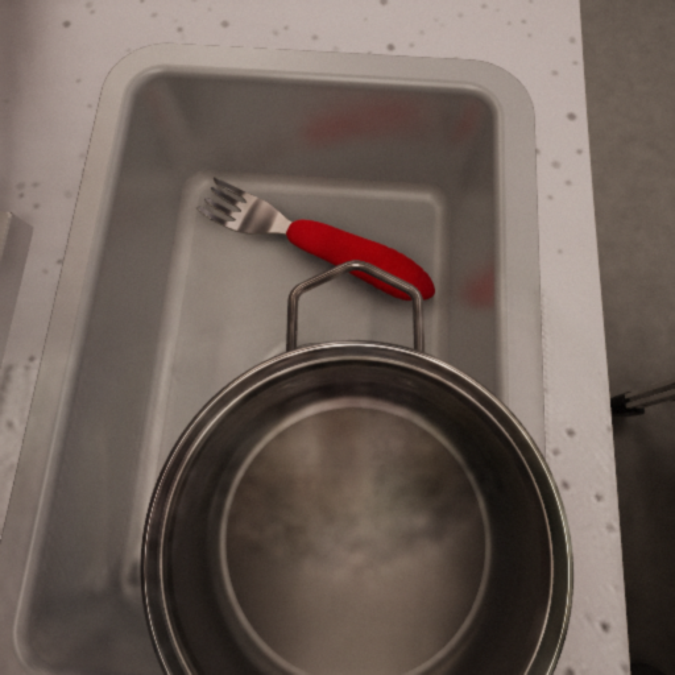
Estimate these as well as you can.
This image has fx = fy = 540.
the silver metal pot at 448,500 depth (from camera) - 15.6 centimeters
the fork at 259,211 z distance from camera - 29.0 centimeters
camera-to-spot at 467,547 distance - 15.2 centimeters
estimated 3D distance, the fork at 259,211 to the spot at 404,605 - 20.9 centimeters
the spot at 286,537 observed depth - 15.4 centimeters
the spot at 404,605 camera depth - 14.9 centimeters
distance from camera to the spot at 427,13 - 24.7 centimeters
